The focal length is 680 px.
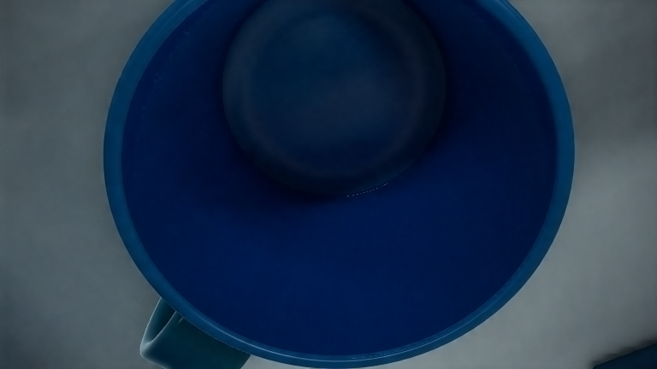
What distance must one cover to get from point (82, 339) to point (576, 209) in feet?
0.346

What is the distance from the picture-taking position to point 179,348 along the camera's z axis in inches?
3.91

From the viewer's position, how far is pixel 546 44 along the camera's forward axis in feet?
0.391

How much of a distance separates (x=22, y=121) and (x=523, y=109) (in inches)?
3.47

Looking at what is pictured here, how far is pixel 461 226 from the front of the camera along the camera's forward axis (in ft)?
0.354

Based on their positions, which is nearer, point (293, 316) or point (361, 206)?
point (293, 316)

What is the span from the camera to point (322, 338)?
10.0 centimetres

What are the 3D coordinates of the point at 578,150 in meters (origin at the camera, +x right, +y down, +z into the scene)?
(0.047, -0.006, 0.128)

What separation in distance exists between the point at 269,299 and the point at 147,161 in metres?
0.028

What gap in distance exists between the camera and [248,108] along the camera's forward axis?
0.396ft

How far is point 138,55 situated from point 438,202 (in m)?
0.058

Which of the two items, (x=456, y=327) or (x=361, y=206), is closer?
(x=456, y=327)

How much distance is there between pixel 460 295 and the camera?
9.9 cm

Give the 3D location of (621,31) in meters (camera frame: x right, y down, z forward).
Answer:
(0.051, -0.027, 0.118)

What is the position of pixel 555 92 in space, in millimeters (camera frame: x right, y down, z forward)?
(27, -11, 80)

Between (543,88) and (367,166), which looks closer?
(543,88)

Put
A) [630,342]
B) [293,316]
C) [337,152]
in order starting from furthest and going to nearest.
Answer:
1. [630,342]
2. [337,152]
3. [293,316]

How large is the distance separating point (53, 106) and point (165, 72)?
0.040 metres

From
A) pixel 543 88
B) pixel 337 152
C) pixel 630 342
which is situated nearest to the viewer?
pixel 543 88

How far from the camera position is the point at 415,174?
123mm

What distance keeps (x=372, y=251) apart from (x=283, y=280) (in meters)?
0.017

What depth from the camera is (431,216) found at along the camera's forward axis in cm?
11.5

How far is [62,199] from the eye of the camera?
13.1 centimetres
